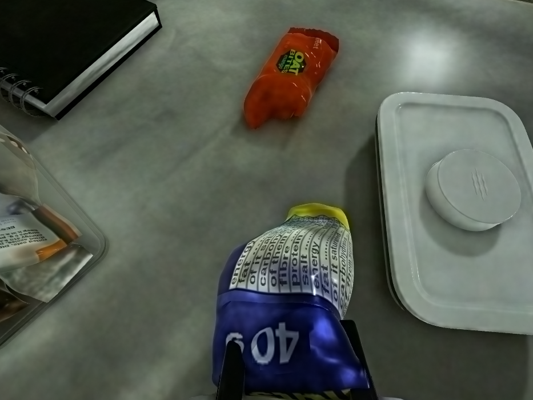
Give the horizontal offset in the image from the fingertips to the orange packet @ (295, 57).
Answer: Right 0.9 centimeters.
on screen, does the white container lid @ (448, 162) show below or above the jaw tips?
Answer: Above.
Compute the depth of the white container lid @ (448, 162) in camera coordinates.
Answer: Around 18.1 centimeters.
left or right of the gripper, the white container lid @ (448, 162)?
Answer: Right.
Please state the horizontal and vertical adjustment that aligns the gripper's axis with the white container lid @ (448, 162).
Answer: Right 10.2 centimeters, up 4.3 centimeters.
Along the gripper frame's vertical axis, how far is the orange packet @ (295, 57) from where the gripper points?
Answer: Up 10.9 centimeters.
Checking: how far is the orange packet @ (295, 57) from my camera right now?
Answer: Around 24.2 centimeters.
